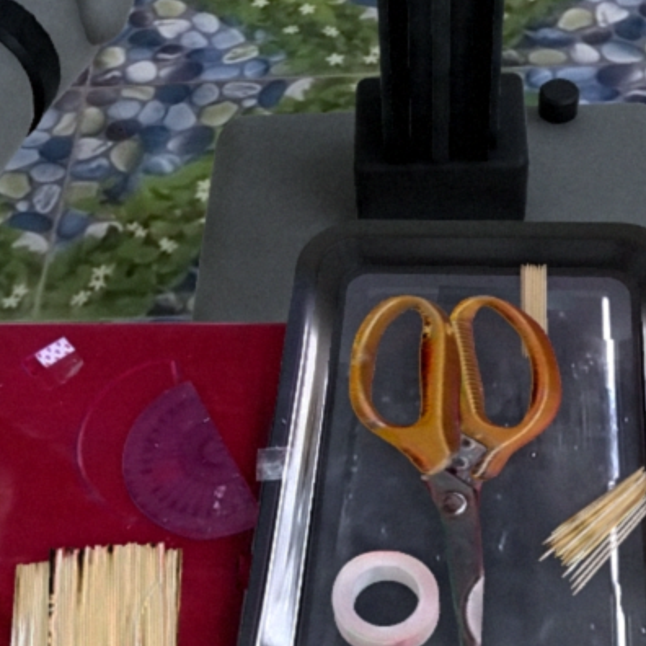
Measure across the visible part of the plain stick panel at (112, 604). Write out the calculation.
Physical size ≈ 5.8 cm
Opposite edges: (48, 606), (166, 603)
Size in pixels = sqrt((166 - 48)^2 + (606 - 603)^2) = 118 px
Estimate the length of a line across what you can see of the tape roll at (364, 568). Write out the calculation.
Physical size ≈ 4.9 cm
Opposite edges: (333, 603), (438, 603)
Size in pixels = 438 - 333 = 105 px
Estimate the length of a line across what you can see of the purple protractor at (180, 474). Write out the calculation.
Physical size ≈ 5.6 cm
Opposite edges: (133, 500), (228, 449)
Size in pixels = sqrt((228 - 133)^2 + (500 - 449)^2) = 108 px
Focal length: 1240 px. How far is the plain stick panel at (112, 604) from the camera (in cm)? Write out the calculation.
Distance from the camera = focal length * physical size / size in pixels = 1240 * 5.8 / 118 = 60.9 cm
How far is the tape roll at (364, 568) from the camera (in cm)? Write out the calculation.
Distance from the camera = focal length * physical size / size in pixels = 1240 * 4.9 / 105 = 57.9 cm
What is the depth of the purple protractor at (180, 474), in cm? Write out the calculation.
Distance from the camera = focal length * physical size / size in pixels = 1240 * 5.6 / 108 = 64.3 cm
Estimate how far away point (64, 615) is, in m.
0.600
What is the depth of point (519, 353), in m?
0.674
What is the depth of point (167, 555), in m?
0.617
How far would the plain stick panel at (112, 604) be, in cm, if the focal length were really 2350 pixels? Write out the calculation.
Distance from the camera = focal length * physical size / size in pixels = 2350 * 5.8 / 118 = 115.5 cm
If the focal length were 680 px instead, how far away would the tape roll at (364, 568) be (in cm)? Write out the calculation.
Distance from the camera = focal length * physical size / size in pixels = 680 * 4.9 / 105 = 31.7 cm
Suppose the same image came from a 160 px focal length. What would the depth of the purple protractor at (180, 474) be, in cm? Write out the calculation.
Distance from the camera = focal length * physical size / size in pixels = 160 * 5.6 / 108 = 8.3 cm
